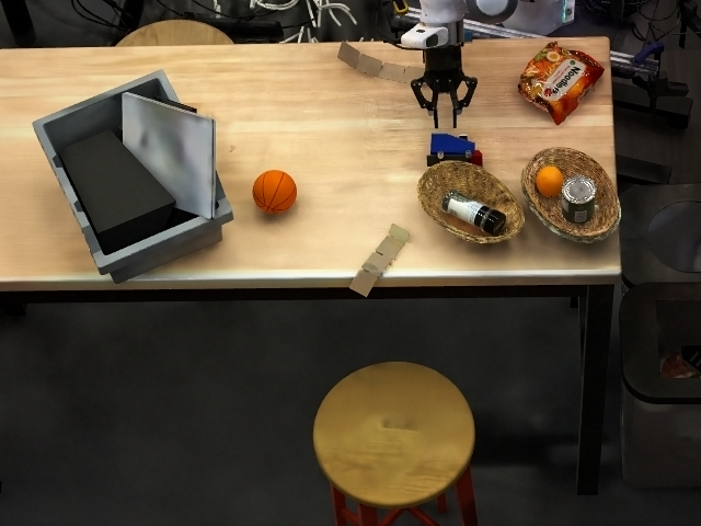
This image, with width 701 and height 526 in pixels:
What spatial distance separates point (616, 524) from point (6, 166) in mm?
1664

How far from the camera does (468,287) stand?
397.7 centimetres

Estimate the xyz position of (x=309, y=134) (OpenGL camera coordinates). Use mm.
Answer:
(-85, 266, -4123)

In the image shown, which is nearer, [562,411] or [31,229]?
[31,229]

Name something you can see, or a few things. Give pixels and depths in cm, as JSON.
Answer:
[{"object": "stool", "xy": [382, 434], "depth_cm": 407.2}, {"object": "can", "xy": [582, 207], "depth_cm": 387.5}, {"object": "flat grey panel", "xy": [188, 135], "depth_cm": 386.0}, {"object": "grey plastic bin", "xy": [58, 133], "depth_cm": 401.0}, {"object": "brown paper", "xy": [368, 67], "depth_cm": 419.3}, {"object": "black trash bin", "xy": [646, 345], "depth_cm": 430.5}]

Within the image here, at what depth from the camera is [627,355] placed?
4295 mm

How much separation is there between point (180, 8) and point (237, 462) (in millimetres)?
1469

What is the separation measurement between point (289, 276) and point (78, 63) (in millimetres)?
729

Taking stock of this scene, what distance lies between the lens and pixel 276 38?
213.51 inches

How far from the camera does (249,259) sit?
3966 millimetres

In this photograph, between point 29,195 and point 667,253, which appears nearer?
point 29,195

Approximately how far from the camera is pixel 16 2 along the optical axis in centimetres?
525.7

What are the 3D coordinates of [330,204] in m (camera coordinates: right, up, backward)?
(-0.041, 0.118, -4.024)

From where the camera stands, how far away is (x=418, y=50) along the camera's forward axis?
4.222 metres

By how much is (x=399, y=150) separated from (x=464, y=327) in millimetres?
1027

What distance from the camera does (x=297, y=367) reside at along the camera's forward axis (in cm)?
498.9

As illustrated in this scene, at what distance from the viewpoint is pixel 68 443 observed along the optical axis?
492.3 centimetres

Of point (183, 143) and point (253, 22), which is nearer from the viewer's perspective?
point (183, 143)
